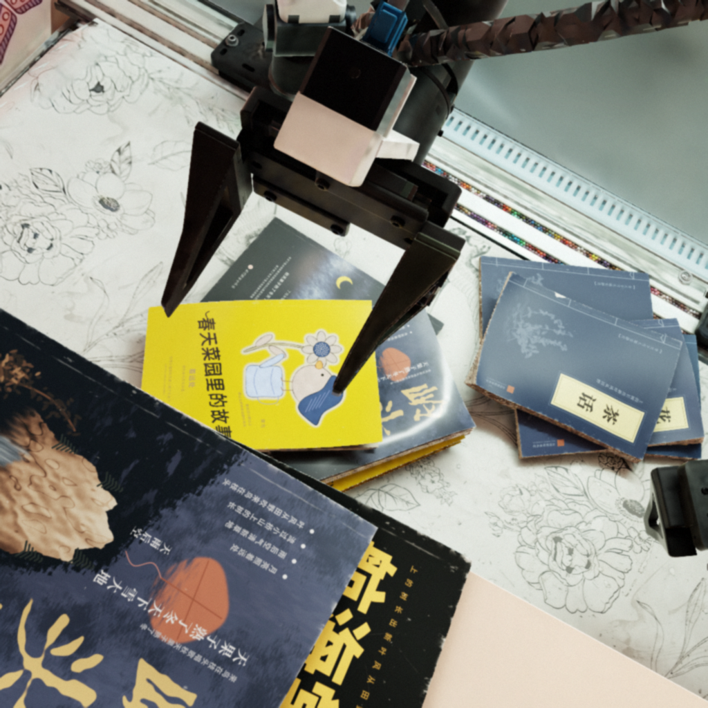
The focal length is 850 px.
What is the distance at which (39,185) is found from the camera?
2.897 feet

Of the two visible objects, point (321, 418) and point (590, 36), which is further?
point (321, 418)

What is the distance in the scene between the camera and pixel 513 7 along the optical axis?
105.7 cm

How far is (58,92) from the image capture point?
3.060 ft

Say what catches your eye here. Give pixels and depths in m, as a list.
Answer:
- dark blue book (534, 362): 0.814 m

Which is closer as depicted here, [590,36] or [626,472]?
[590,36]

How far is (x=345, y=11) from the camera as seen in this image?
80.9 centimetres

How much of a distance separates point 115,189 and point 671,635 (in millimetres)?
697

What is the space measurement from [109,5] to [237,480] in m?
0.83

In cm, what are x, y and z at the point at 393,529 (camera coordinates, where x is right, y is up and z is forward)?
(1.7, -7.3, 35.6)

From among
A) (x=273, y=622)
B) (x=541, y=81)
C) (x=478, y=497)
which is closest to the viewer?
(x=273, y=622)

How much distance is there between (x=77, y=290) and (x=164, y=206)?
0.13 meters

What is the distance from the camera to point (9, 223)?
2.825 feet

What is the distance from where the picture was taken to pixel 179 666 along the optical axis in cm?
30.7

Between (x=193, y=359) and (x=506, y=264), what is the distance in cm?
34.7

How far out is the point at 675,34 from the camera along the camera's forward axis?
1.07m

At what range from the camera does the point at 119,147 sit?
0.91 meters

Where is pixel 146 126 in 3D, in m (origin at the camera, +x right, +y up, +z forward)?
(-0.226, 0.247, 0.929)
